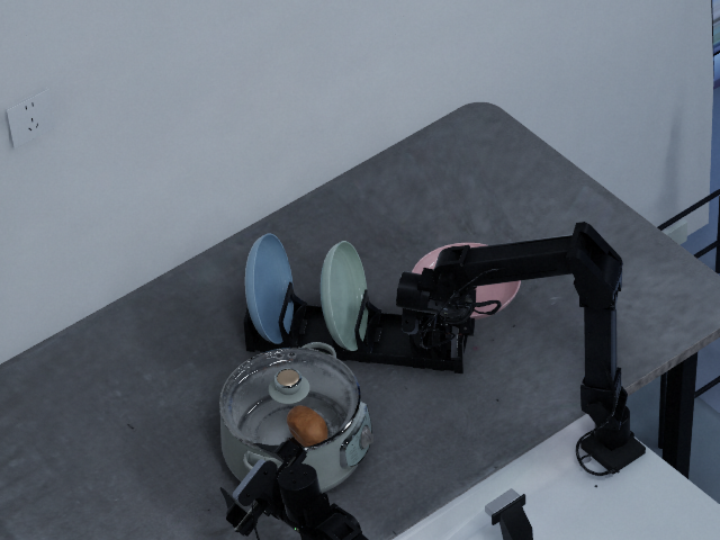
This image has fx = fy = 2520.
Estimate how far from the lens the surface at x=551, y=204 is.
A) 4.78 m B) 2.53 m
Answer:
A)
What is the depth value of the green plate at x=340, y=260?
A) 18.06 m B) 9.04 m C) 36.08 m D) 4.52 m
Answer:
D)
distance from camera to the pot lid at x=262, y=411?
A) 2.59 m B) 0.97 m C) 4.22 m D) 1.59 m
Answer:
C)
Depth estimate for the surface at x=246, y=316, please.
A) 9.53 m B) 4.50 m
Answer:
B)
